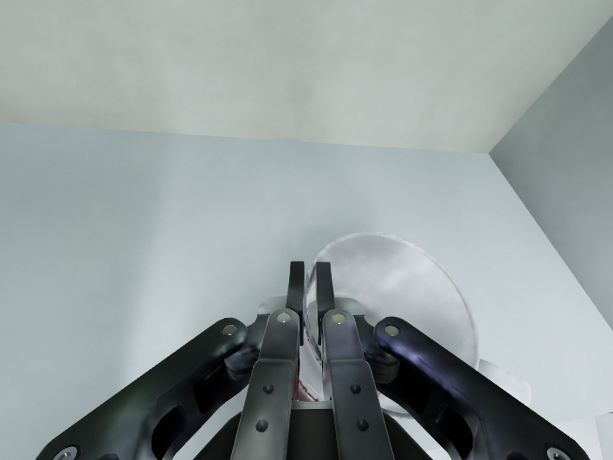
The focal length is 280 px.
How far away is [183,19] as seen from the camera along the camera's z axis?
0.757ft

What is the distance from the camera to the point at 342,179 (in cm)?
32.2

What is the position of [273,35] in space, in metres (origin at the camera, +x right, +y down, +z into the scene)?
(-0.030, -0.172, 0.248)

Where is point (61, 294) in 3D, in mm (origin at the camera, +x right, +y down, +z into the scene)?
(-177, 46, 202)

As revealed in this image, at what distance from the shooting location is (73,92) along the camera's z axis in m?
0.266

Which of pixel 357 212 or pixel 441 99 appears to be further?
pixel 441 99

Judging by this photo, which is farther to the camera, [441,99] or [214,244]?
[441,99]

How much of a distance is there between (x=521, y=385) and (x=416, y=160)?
29.0 cm

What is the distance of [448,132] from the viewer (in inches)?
14.43

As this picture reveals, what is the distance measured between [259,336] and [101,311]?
164mm

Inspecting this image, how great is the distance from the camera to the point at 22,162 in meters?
0.259

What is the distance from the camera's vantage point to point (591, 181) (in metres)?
0.287

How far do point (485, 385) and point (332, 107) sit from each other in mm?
298

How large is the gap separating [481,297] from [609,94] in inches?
9.27

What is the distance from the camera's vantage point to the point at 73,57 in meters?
0.243

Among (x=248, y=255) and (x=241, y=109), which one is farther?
(x=241, y=109)

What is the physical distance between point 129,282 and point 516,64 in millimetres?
431

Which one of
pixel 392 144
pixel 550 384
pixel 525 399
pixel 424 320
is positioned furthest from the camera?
pixel 392 144

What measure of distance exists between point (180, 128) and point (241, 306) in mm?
215

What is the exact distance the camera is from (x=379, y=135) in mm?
356

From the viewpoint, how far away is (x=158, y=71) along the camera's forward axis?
26.1 centimetres

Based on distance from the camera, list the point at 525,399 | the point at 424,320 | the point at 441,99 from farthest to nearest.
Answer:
the point at 441,99 > the point at 424,320 > the point at 525,399

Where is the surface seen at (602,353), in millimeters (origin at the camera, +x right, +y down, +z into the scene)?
(271, 114, 253)
